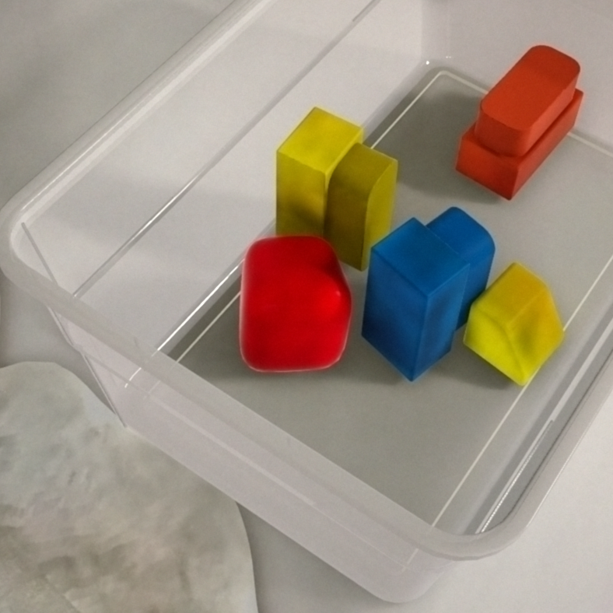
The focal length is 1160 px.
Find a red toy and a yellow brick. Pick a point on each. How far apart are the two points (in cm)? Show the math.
Red toy: at (292, 285), depth: about 44.9 cm
Yellow brick: at (512, 324), depth: about 46.9 cm
Offset across the image: about 9.0 cm
Depth offset = 46.9 - 44.9 = 2.0 cm
Straight-line distance = sqrt(offset across the image^2 + depth offset^2) = sqrt(9.0^2 + 2.0^2) = 9.2 cm
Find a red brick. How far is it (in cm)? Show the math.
Location: (519, 132)
Opposite edges: (471, 179), (574, 58)
Apparent size = sqrt((574 - 471)^2 + (179 - 58)^2) = 159 px
Actual size: about 7.4 cm
Depth = focal length * actual size / apparent size = 1160 * 7.4 / 159 = 54.0 cm
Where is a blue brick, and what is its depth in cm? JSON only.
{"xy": [449, 278], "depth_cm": 43.9}
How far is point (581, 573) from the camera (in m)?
0.439
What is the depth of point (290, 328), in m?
0.454
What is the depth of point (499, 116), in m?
0.521
